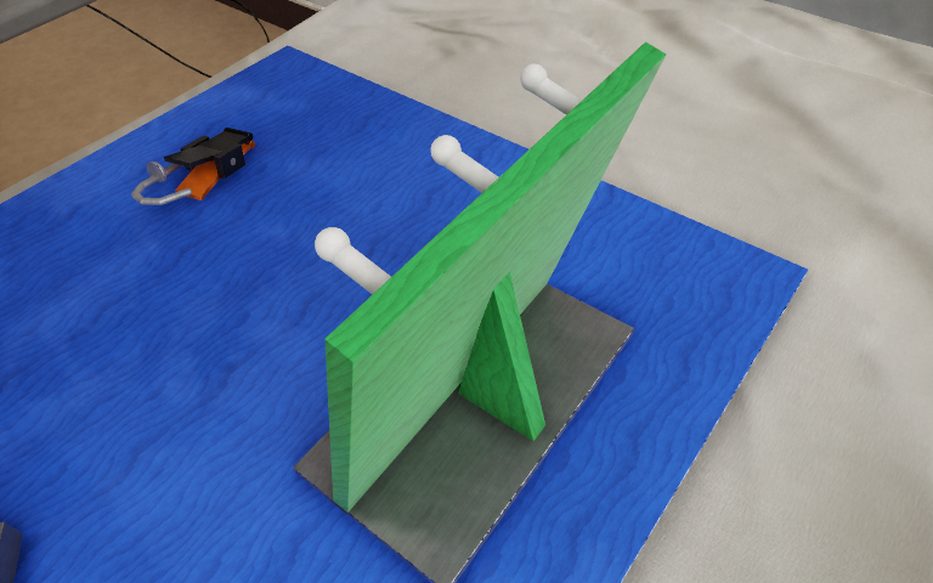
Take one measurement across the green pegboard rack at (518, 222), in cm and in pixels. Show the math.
Actual size ≈ 23.2 cm
Endpoints: (324, 496), (647, 42)
Apparent size = √((647 − 324)² + (496 − 42)²) = 557 px
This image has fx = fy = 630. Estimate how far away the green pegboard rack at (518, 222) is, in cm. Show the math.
Distance from the camera = focal length × actual size ÷ apparent size = 630 × 23.2 ÷ 557 = 26.2 cm
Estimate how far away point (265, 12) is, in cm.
155.3
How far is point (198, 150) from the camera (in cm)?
48.1
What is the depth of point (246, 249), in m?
0.439
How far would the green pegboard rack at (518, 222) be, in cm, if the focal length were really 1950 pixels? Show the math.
Distance from the camera = focal length × actual size ÷ apparent size = 1950 × 23.2 ÷ 557 = 81.2 cm
